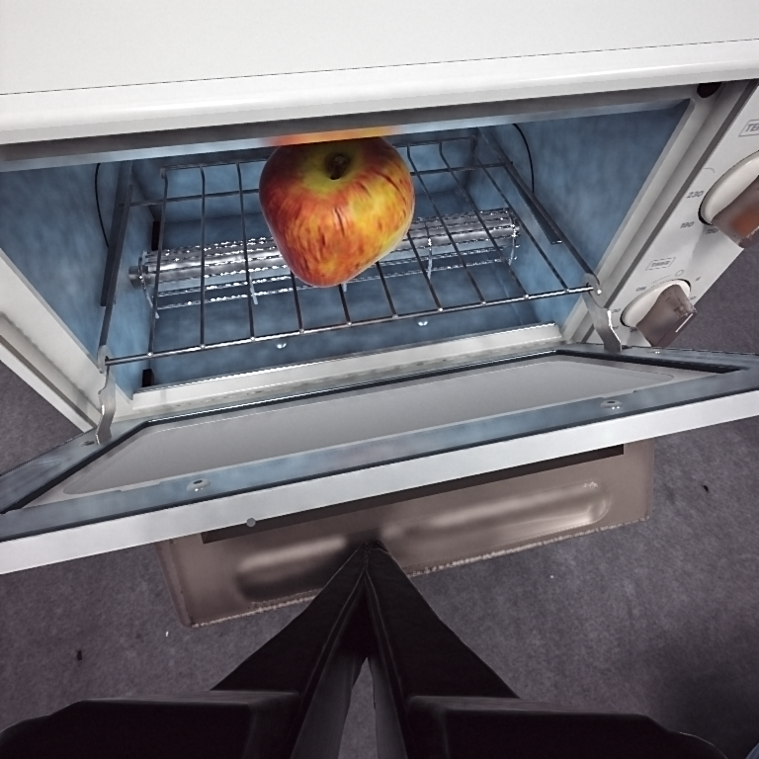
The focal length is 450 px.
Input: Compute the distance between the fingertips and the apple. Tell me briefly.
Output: roughly 136 mm
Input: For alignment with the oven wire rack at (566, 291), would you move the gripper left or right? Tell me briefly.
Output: Confirmed: right.
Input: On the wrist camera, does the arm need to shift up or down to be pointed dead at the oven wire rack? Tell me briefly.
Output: That's a move up.
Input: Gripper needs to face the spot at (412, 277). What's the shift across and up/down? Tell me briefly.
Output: Shift it 29 mm right and 73 mm up.
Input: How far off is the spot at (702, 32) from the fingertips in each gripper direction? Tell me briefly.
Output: That's 118 mm right, 158 mm up and 77 mm forward.
